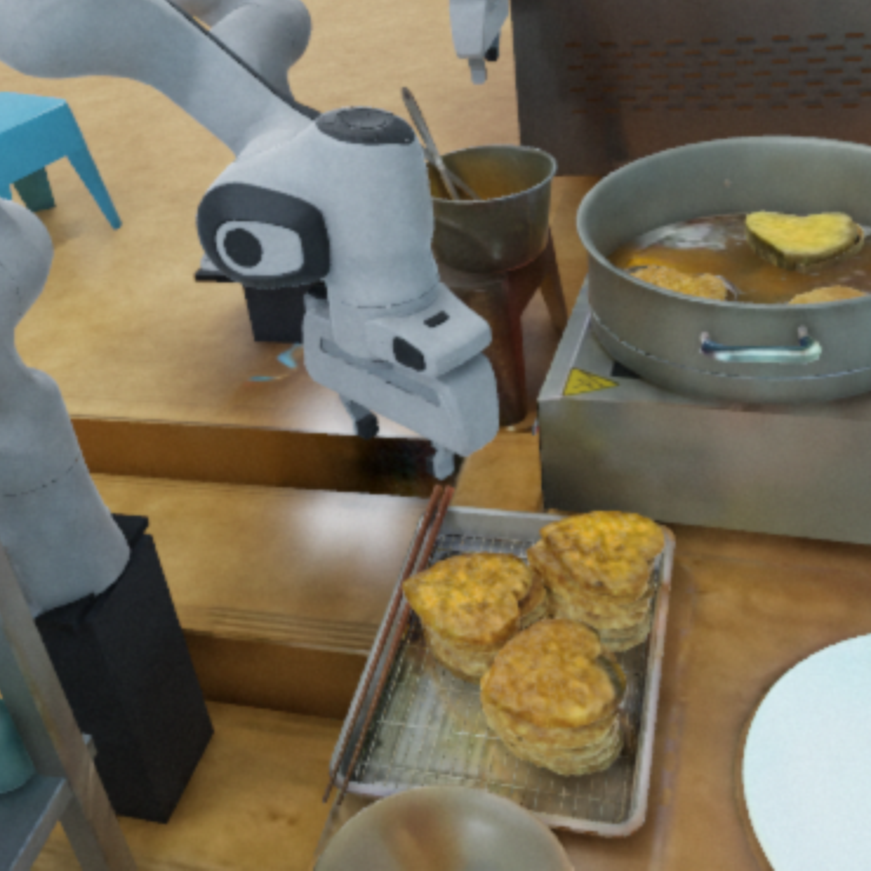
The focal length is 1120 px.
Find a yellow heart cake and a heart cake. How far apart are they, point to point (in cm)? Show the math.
Yellow heart cake: pixel (810, 245), depth ≈ 134.9 cm
Heart cake: pixel (561, 669), depth ≈ 104.3 cm
Gap across the image ≈ 56.4 cm
Depth gap = 134.9 - 104.3 = 30.6 cm
Total distance = sqrt(gap across the image^2 + depth gap^2) = sqrt(56.4^2 + 30.6^2) = 64.2 cm
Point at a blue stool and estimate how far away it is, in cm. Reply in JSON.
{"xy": [41, 125], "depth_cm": 209.7}
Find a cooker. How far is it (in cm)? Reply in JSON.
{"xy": [848, 460], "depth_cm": 117.0}
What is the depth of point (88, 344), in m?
1.89
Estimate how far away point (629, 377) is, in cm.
125.7
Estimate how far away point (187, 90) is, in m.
0.90
